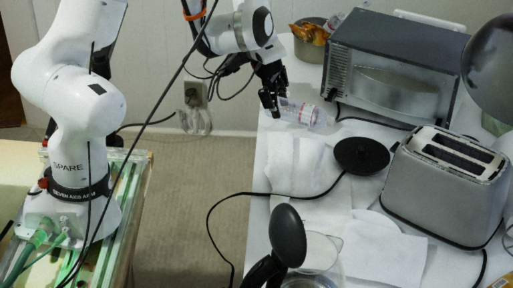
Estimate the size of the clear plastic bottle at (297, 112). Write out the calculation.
Real size: about 13.0 cm
Endpoints: (278, 107), (326, 120)
Apparent size = sqrt((326 - 278)^2 + (120 - 107)^2) = 50 px
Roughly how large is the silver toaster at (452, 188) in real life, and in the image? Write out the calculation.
Real size: about 26.2 cm
Endpoints: (391, 162), (504, 211)
Apparent size = sqrt((504 - 391)^2 + (211 - 162)^2) = 123 px
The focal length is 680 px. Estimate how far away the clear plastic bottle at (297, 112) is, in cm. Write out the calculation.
Depth = focal length * real size / apparent size = 680 * 13.0 / 50 = 176.8 cm
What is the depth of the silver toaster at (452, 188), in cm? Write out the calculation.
Depth = focal length * real size / apparent size = 680 * 26.2 / 123 = 144.8 cm
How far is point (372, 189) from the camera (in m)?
1.620
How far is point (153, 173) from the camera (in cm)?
278.2
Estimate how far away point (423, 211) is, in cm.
146.5
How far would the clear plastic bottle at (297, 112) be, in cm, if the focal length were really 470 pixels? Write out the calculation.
Depth = focal length * real size / apparent size = 470 * 13.0 / 50 = 122.2 cm
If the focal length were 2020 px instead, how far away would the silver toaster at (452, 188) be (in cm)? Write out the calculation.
Depth = focal length * real size / apparent size = 2020 * 26.2 / 123 = 430.3 cm
